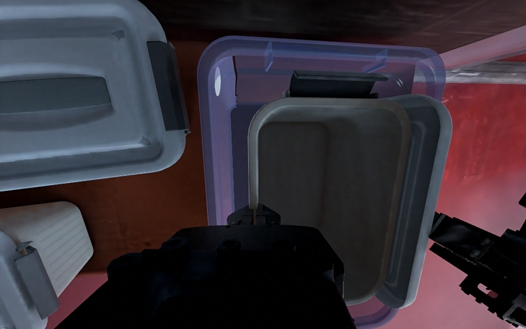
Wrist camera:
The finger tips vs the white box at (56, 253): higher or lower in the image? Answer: Higher.
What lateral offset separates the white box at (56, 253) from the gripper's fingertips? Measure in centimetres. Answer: 29.5 cm left.
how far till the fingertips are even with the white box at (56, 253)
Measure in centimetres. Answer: 6.6 cm.
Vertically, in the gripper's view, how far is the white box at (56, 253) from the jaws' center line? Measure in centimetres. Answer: 8.1 cm down.
